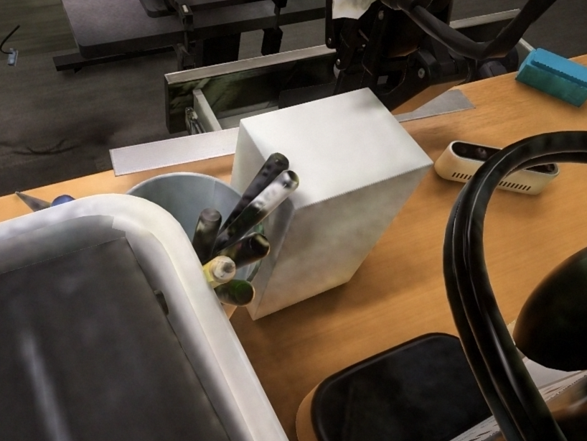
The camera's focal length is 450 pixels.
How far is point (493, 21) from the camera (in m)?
0.662
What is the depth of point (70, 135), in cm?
161.5
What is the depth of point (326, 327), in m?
0.281
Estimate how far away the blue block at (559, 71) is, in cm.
43.8
